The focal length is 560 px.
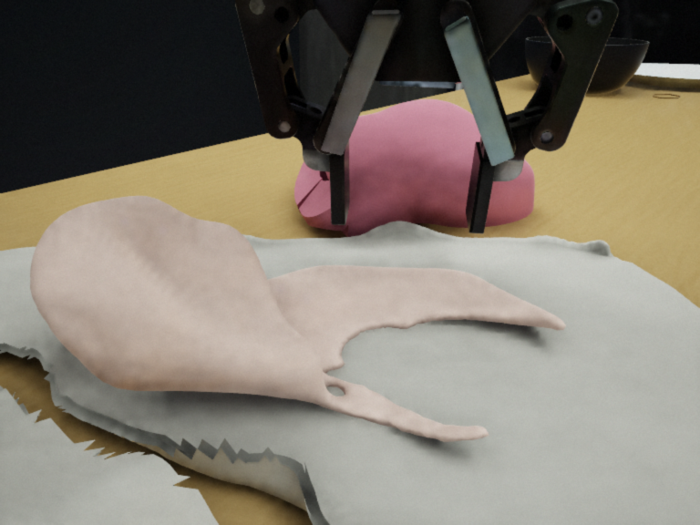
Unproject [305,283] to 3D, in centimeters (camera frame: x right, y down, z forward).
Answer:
(-1.8, 0.8, 22.6)

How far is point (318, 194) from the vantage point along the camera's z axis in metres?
0.329

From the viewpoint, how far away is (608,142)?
53.5 centimetres

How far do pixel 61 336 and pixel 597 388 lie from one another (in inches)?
6.69

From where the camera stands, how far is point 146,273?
0.503 feet

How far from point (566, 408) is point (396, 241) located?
14.9 centimetres

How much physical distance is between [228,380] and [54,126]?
2.058 m

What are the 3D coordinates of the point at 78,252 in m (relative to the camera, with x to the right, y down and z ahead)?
(-0.073, -0.003, 0.150)

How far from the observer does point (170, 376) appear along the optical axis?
154 mm

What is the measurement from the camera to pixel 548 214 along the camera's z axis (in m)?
0.356

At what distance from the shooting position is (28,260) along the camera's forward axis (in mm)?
285

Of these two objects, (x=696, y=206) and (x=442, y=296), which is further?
(x=696, y=206)

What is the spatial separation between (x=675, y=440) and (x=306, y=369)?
11.5cm

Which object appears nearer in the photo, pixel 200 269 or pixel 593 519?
pixel 593 519

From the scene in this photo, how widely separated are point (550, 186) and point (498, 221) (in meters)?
0.098

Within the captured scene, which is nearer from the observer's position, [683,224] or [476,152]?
[476,152]

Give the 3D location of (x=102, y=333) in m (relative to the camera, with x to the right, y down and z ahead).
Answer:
(-0.065, 0.019, 0.147)

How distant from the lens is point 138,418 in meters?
0.175

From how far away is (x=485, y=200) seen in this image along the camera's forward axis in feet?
0.822

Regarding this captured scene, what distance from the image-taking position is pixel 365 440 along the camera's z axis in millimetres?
169

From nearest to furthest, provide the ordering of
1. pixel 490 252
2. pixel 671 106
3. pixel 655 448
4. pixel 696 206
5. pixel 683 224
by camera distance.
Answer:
pixel 655 448
pixel 490 252
pixel 683 224
pixel 696 206
pixel 671 106

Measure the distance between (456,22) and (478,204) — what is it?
0.268 feet

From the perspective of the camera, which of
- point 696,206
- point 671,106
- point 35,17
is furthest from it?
point 35,17
